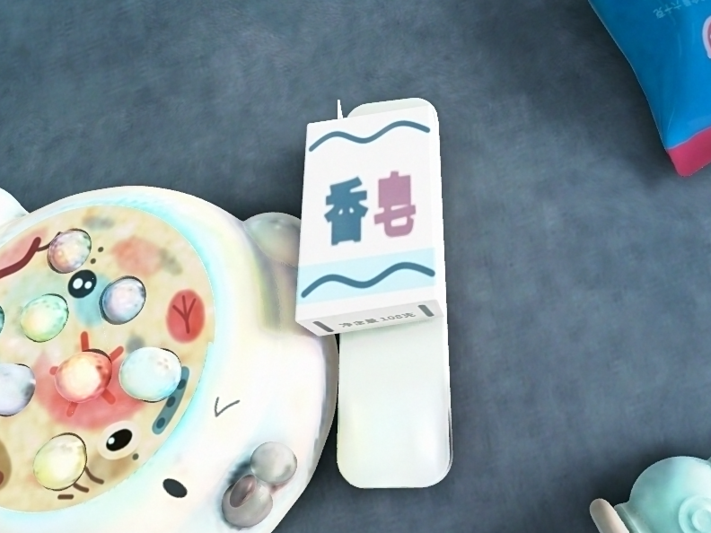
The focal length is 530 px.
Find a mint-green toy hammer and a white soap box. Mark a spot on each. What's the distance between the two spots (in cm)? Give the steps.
Mint-green toy hammer: pixel (699, 507), depth: about 19.8 cm
White soap box: pixel (373, 255), depth: about 22.8 cm
Gap across the image: about 15.8 cm
Depth gap = 22.8 - 19.8 = 3.0 cm
Straight-line distance = sqrt(gap across the image^2 + depth gap^2) = sqrt(15.8^2 + 3.0^2) = 16.1 cm
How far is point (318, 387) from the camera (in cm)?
24.8
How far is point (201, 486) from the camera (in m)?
0.226
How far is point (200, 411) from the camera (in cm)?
22.8
